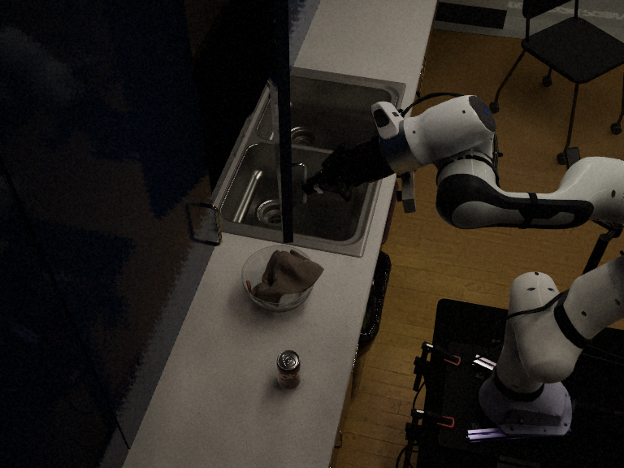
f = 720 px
Between the cupboard door at pixel column 281, row 10 and the clear bowl at pixel column 254, row 273, the one closer to the camera is the cupboard door.
From the camera's viewpoint, the farther of the spot at pixel column 49, row 175 and the spot at pixel column 194, row 370 is the spot at pixel column 194, row 370.
Weighing the spot at pixel column 572, row 394 against the spot at pixel column 6, row 446 for camera distance, the nearer is the spot at pixel column 6, row 446.
Along the camera's viewing axis, the soda can at pixel column 290, row 359 is 173cm out.
Of the pair the spot at pixel column 175, row 194 and the brown towel at pixel column 296, row 276, the one farther out is the brown towel at pixel column 296, row 276.
The depth at the spot at pixel column 249, row 463 is 167cm.
